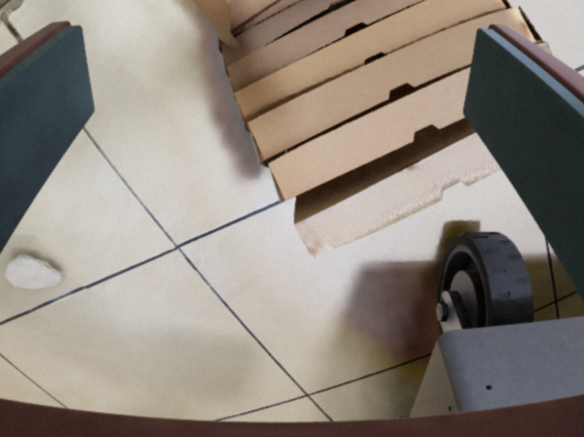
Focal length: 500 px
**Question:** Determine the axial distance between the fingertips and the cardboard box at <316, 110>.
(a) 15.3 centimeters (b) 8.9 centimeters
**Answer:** (a) 15.3 centimeters

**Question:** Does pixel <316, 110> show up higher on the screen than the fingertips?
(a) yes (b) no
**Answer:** (b) no

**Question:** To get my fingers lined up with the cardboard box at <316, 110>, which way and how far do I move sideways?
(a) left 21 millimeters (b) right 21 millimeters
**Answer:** (b) right 21 millimeters

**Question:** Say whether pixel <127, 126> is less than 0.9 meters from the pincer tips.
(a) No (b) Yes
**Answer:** (b) Yes

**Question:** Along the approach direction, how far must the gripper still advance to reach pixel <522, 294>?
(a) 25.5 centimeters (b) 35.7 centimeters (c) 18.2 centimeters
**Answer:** (c) 18.2 centimeters

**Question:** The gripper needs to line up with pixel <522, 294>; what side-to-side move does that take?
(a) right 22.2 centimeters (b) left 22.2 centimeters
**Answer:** (a) right 22.2 centimeters

